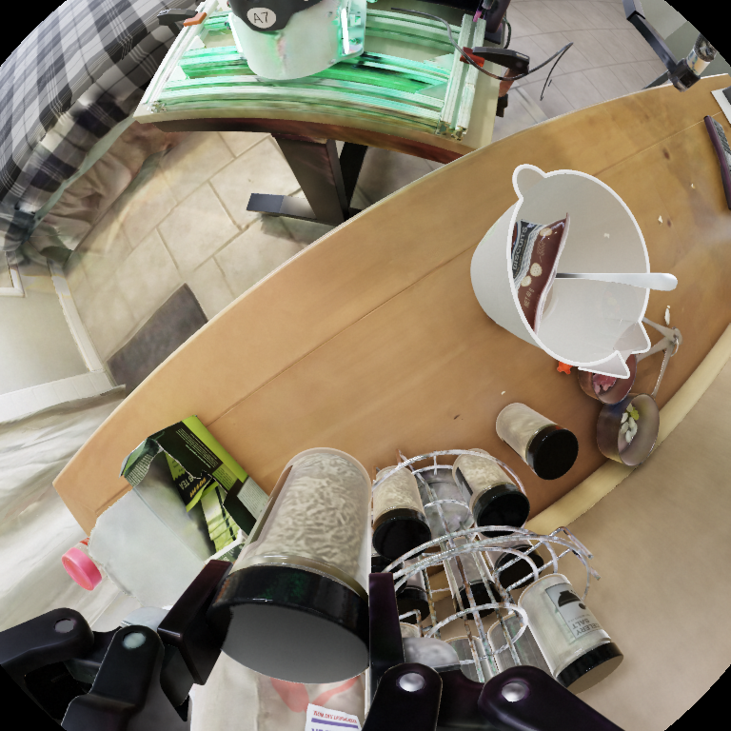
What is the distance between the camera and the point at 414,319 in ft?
0.975

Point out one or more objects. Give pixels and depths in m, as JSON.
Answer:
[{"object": "celery salt jar", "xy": [561, 640], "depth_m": 0.122}, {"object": "wire spice rack", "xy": [439, 508], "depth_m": 0.269}]

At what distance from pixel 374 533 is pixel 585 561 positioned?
150 mm

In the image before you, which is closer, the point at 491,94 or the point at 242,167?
the point at 491,94

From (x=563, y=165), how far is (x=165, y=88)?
0.582 metres

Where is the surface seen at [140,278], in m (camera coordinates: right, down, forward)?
(-0.988, -0.382, 1.157)

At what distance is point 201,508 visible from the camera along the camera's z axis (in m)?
0.304

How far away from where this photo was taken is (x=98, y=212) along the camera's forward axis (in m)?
1.074

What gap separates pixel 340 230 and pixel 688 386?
0.492m

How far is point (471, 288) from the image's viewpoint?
29.2 cm

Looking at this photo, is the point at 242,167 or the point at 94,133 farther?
the point at 242,167

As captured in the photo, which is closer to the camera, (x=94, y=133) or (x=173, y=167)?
(x=94, y=133)

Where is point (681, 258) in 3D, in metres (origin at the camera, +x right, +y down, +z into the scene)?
(0.431, -0.146, 0.277)

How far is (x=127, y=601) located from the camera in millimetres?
593

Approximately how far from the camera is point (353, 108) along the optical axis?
346 mm

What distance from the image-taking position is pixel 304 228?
1.130 metres

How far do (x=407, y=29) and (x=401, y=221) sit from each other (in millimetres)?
377

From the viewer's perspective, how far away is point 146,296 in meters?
1.169
